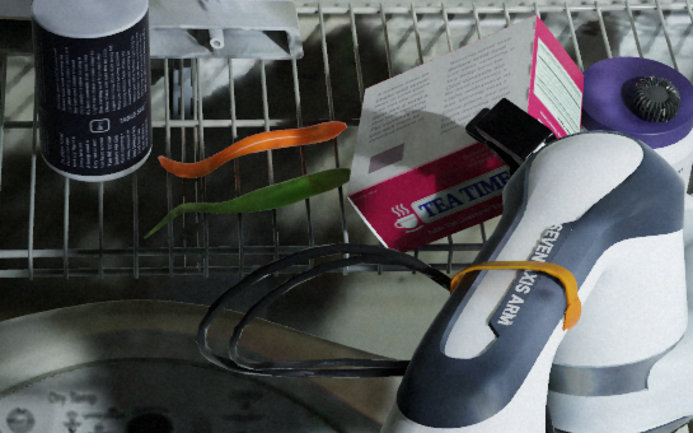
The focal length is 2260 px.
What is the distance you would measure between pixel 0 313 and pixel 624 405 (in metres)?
0.942

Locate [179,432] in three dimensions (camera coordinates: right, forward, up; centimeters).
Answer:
(-13.1, 177.3, -16.9)

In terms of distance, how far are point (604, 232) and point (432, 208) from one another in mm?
394

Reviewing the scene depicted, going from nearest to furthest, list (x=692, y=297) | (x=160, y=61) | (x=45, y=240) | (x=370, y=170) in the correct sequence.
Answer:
(x=692, y=297) < (x=370, y=170) < (x=160, y=61) < (x=45, y=240)

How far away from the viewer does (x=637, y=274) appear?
123.4 centimetres

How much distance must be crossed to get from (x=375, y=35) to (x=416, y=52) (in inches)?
1.60

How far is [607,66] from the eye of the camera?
5.445 ft

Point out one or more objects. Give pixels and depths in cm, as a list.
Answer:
- dark blue can [112, 115]: 162.9 cm
- long flat bar [281, 38]: 180.2 cm

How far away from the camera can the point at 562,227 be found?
3.935ft

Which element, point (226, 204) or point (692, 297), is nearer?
point (692, 297)

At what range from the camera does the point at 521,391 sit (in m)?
1.122

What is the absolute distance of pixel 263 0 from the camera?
70.42 inches

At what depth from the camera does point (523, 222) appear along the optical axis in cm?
121.4

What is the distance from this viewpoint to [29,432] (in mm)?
1766

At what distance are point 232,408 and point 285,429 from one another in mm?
46

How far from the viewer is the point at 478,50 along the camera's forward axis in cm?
162.6

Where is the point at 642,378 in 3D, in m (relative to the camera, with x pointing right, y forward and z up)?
(0.165, 1.263, -0.090)

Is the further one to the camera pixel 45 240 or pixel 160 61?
pixel 45 240
